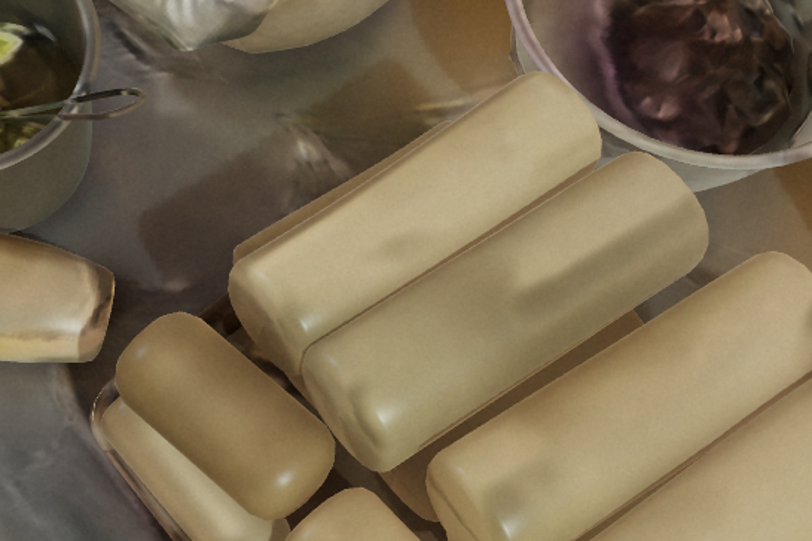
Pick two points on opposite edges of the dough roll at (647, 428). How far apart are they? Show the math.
Physical size ≈ 5.3 cm
Edge pixels: (597, 353), (677, 472)
Size in the image = √((677 − 597)² + (472 − 353)²) = 143 px
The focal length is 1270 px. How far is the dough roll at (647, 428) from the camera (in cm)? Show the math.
Distance = focal length × physical size / size in the image = 1270 × 5.3 / 143 = 47.1 cm
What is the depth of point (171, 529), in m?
0.512
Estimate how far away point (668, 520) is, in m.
0.448
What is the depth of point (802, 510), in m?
0.449
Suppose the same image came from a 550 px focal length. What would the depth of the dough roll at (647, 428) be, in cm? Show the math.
Distance = focal length × physical size / size in the image = 550 × 5.3 / 143 = 20.4 cm
